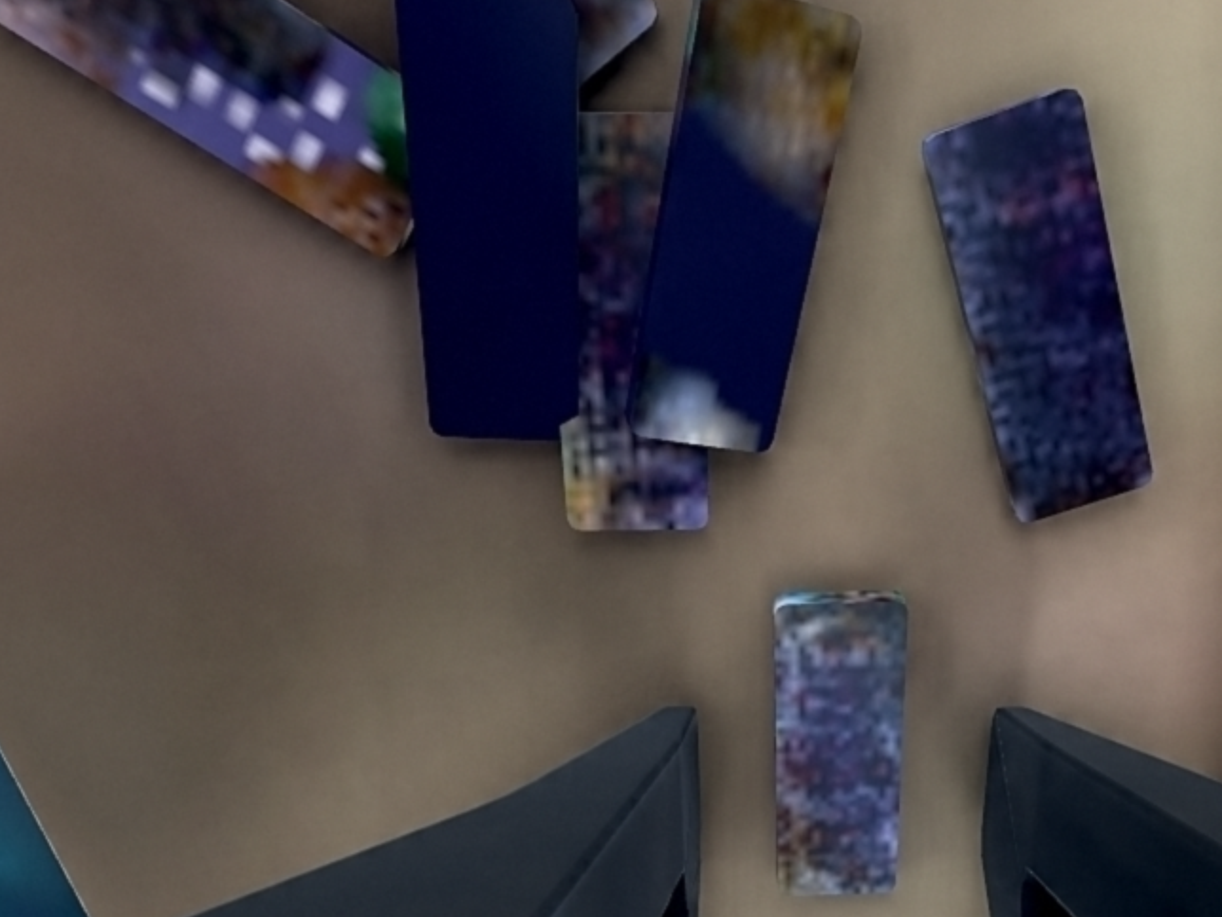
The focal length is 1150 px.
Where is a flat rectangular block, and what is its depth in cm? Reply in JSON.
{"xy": [830, 750], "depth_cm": 9.2}
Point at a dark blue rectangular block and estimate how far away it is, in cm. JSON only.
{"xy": [467, 82], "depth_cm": 6.8}
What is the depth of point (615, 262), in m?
0.07
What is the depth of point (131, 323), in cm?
7.8
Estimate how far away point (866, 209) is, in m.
0.08
